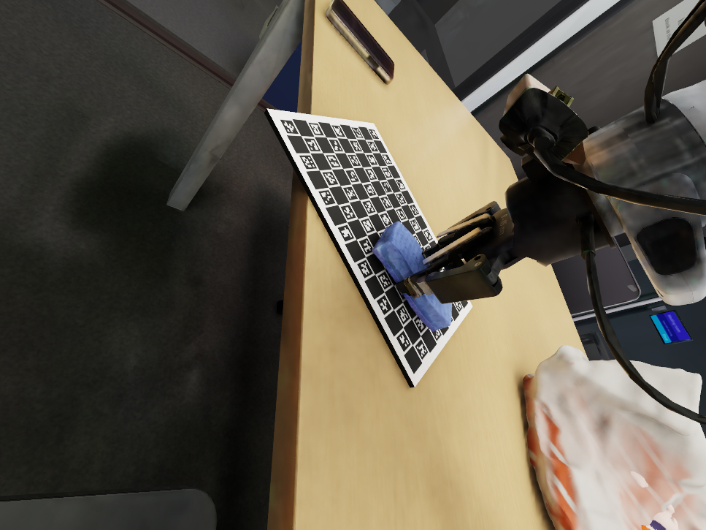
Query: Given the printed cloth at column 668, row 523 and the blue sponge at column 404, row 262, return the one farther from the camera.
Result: Probably the printed cloth.
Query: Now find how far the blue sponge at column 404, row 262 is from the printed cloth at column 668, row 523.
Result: That's roughly 46.6 cm.
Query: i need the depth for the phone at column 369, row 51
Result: Maybe 54.7 cm.
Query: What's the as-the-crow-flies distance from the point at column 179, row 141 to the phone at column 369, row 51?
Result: Best guess: 118.5 cm.
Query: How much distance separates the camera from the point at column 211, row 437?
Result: Roughly 104.3 cm from the viewpoint.
